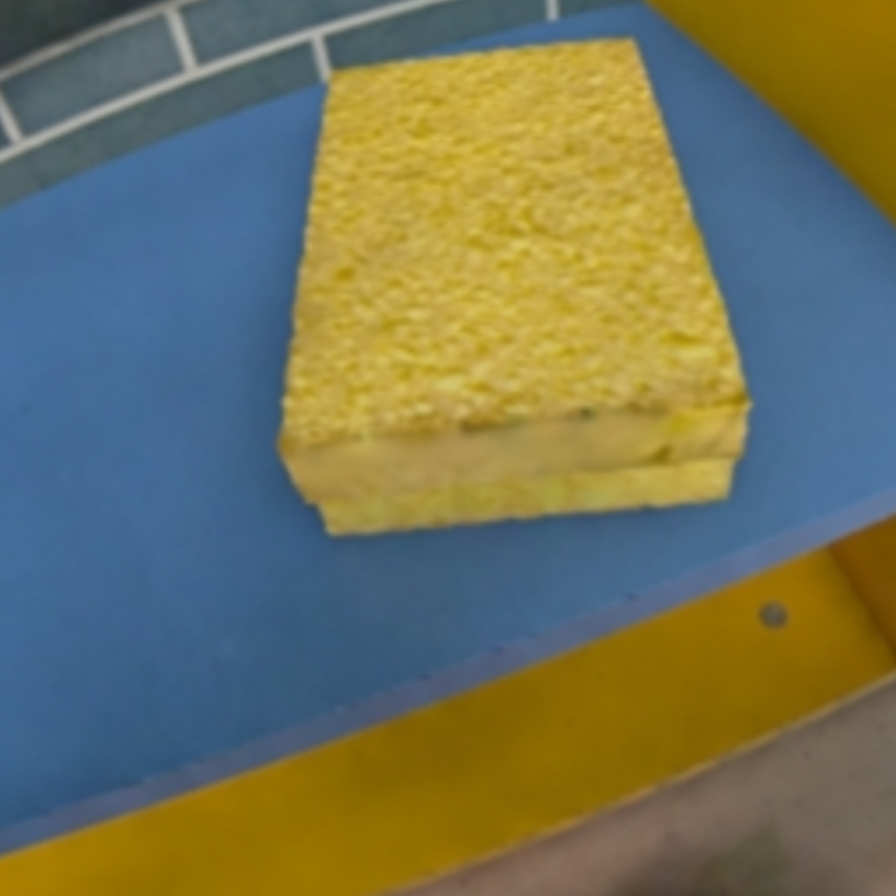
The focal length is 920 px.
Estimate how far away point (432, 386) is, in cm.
14.8
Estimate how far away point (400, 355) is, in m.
0.152
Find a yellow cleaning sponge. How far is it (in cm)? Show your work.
Pixel: (526, 176)
Opposite edges: (297, 289), (702, 244)
Size in pixels = sqrt((702 - 297)**2 + (289 - 244)**2) = 407 px
True size ~ 7.5 cm
Depth = focal length * true size / size in pixels = 920 * 7.5 / 407 = 17.0 cm
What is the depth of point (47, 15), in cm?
33.4
